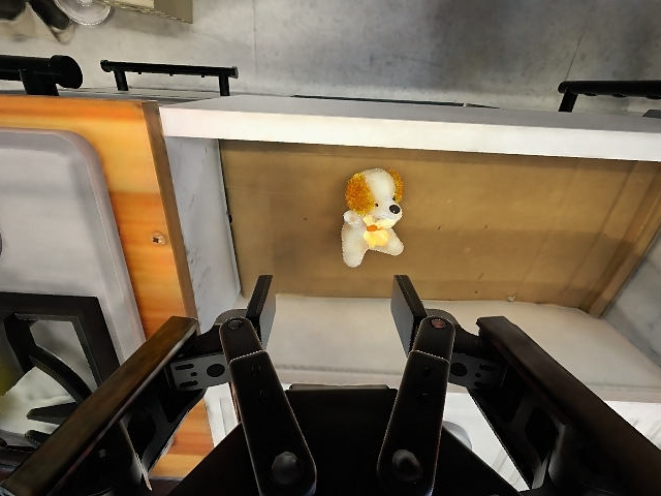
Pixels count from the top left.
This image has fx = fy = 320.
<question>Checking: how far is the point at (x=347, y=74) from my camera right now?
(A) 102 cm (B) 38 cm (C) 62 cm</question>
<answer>C</answer>
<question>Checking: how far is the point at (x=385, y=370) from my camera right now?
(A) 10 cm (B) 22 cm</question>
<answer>B</answer>
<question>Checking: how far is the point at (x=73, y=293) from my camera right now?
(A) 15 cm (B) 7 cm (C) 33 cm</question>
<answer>A</answer>
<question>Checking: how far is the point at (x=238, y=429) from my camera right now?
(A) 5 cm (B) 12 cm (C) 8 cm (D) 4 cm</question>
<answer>C</answer>
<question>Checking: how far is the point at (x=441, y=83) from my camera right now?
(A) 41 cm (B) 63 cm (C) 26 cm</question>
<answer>B</answer>
